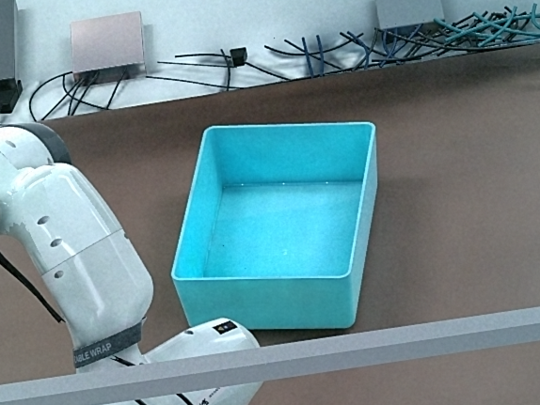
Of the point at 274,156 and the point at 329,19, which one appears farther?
the point at 329,19

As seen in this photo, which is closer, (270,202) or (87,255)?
(87,255)

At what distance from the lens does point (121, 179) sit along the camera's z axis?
4675 mm

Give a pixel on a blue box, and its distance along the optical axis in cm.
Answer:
[293, 194], 459.0 cm

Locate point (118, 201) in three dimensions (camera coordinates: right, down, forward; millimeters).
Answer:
(-215, -1, 4640)

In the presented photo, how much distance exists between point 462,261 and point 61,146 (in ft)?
2.51

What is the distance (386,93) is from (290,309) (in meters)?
0.51

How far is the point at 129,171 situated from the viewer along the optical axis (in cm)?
468.7

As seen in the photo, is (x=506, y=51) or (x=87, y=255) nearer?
(x=87, y=255)

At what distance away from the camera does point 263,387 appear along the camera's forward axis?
430.5 cm

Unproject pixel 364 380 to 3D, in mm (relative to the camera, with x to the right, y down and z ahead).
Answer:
(124, 232, 4290)

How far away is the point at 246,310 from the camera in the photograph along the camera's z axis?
4.36 m

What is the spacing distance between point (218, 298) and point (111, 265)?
61.4 cm

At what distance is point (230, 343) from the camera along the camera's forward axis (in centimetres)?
378.7

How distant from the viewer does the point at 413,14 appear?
4.85m

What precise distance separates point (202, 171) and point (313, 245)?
0.19m

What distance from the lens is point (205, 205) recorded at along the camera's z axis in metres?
4.53

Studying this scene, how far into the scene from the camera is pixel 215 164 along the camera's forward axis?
4.60 metres
